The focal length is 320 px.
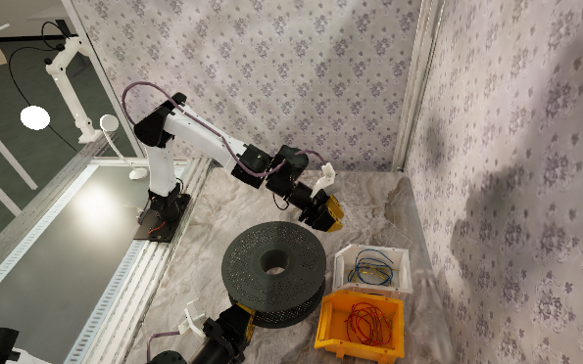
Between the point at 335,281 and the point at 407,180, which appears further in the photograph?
the point at 407,180

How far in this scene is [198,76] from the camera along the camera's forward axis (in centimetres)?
104.1

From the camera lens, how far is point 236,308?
582 mm

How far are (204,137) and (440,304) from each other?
686mm

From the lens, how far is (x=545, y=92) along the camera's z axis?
1.390 feet

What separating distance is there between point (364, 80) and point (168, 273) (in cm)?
81.0

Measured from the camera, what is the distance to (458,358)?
67.5 cm

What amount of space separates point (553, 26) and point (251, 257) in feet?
1.892

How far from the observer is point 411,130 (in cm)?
107.1

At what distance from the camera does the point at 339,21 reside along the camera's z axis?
0.887 meters

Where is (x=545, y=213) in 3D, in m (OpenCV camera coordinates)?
(0.331, 0.042, 0.418)

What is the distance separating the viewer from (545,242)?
41.6 centimetres

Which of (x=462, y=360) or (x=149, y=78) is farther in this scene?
(x=149, y=78)

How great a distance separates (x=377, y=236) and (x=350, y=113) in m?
0.414

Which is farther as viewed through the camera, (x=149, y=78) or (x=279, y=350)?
(x=149, y=78)

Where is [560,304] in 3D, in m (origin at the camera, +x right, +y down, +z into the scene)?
(0.325, 0.148, 0.385)

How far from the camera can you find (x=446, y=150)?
30.54 inches
